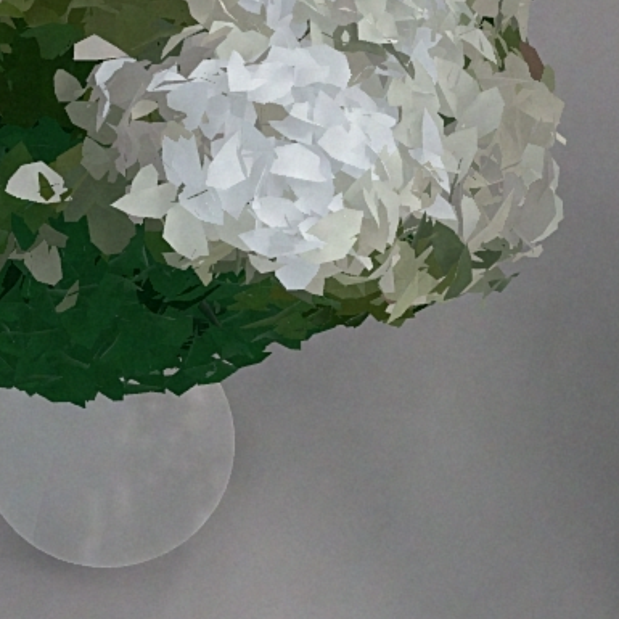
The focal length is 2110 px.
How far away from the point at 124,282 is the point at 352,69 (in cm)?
9.5

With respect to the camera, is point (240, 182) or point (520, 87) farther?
point (520, 87)

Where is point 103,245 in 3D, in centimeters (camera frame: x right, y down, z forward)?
(-6.1, -1.9, 62.0)

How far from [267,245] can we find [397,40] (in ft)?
0.293

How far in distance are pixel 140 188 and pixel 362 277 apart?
0.227 feet

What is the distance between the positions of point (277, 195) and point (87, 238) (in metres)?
0.062

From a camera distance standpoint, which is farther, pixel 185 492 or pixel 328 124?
pixel 185 492

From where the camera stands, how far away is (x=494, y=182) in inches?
25.90

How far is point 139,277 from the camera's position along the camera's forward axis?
0.641m

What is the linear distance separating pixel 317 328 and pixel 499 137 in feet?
0.294

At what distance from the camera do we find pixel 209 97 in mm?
594

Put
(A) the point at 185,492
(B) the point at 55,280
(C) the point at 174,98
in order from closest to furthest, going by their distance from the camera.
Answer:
(C) the point at 174,98
(B) the point at 55,280
(A) the point at 185,492

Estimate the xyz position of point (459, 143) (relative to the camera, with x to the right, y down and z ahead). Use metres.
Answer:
(0.046, -0.051, 0.655)

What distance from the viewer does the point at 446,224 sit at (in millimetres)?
647

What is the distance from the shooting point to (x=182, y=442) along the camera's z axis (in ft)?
2.689

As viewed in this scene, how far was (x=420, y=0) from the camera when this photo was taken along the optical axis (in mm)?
661

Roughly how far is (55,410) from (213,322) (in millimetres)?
146

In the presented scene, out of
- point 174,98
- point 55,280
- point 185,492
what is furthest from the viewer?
point 185,492

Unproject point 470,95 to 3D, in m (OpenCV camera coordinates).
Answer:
(0.050, -0.067, 0.661)

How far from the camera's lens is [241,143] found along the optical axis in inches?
23.42

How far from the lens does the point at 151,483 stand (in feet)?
2.689

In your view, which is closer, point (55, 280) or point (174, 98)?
point (174, 98)

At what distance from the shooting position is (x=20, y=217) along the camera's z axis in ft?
2.063
